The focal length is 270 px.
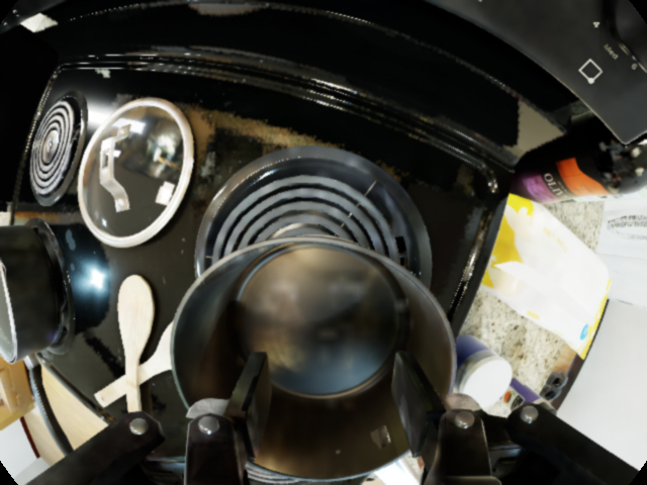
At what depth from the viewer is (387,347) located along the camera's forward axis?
0.239 metres

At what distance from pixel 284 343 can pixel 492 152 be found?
284 millimetres

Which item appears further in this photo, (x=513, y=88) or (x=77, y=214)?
(x=77, y=214)

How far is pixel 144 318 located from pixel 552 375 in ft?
6.656

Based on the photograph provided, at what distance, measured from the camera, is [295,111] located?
24.3cm

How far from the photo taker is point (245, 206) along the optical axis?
9.37 inches

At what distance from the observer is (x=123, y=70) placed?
24.3cm

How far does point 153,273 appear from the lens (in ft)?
0.841

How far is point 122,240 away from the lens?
23.6 cm

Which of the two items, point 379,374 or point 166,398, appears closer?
point 379,374

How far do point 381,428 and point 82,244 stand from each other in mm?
406

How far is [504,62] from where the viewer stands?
0.143 m

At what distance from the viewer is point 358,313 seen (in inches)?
9.35

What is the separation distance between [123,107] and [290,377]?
366mm

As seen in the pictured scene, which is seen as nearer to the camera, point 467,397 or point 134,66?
point 467,397

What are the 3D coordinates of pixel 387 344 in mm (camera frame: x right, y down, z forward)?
(61, 97, 239)

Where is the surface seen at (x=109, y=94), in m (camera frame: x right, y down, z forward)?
(-0.293, -0.203, 0.246)
